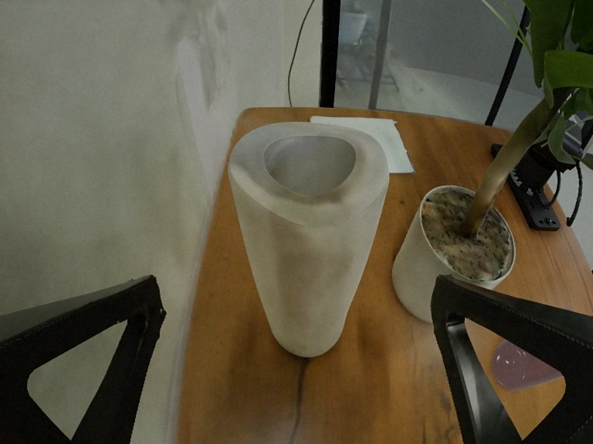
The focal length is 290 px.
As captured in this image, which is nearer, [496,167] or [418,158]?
[496,167]

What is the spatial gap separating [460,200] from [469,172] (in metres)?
0.229

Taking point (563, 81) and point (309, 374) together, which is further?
point (309, 374)

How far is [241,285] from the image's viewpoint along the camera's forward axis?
0.315m

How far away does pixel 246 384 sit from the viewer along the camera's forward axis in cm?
25.0

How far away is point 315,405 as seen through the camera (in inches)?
9.40

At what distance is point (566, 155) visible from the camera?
0.278ft

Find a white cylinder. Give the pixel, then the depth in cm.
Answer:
(319,254), 12.9 cm

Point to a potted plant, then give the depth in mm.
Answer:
(478, 231), 235 mm

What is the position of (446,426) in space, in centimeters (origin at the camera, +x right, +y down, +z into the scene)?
(14.9, 20.4, 21.6)

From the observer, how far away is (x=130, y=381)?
0.065 meters

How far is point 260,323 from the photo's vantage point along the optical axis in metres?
0.289

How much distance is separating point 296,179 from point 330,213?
0.057 metres

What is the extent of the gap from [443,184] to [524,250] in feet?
0.536

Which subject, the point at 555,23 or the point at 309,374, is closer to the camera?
the point at 555,23

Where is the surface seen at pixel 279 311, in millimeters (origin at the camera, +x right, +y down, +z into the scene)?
(-11, 59, 188)

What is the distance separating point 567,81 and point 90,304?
176mm

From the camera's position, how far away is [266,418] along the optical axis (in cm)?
23.0

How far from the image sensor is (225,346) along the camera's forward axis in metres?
0.273
